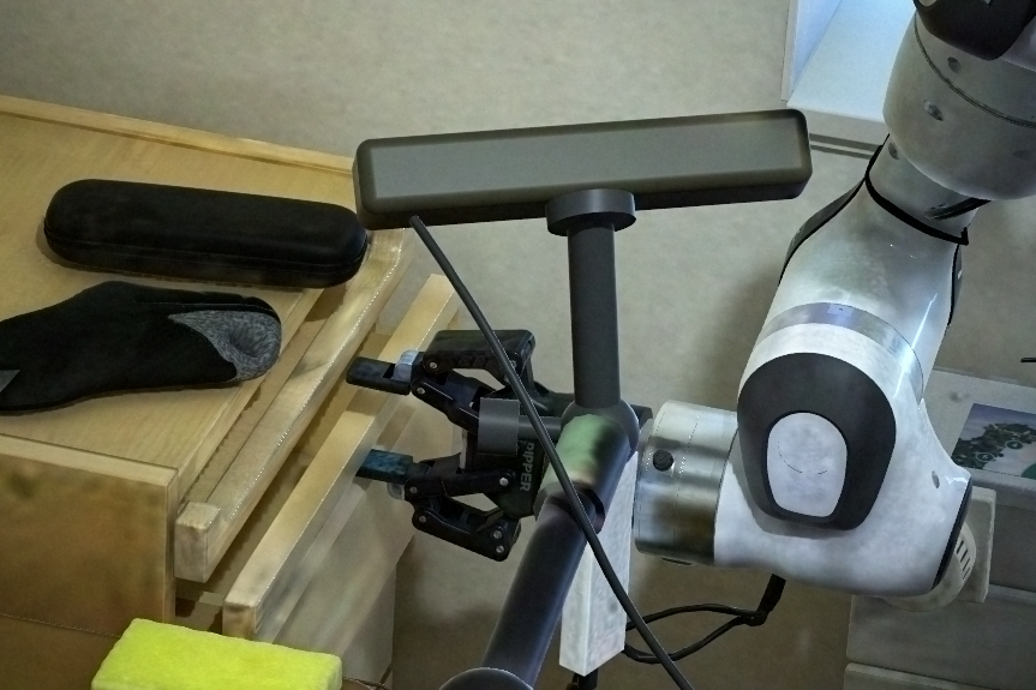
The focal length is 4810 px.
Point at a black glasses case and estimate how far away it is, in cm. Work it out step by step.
Location: (136, 225)
Edges: (44, 218), (365, 251)
Apparent size = √((365 - 44)² + (251 - 218)²) = 323 px
Actual size ≈ 18.4 cm
Distance = focal length × actual size / apparent size = 4810 × 18.4 / 323 = 274.0 cm
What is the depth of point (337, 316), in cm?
280.1
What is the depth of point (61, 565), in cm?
259.7
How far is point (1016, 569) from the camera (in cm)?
286.1
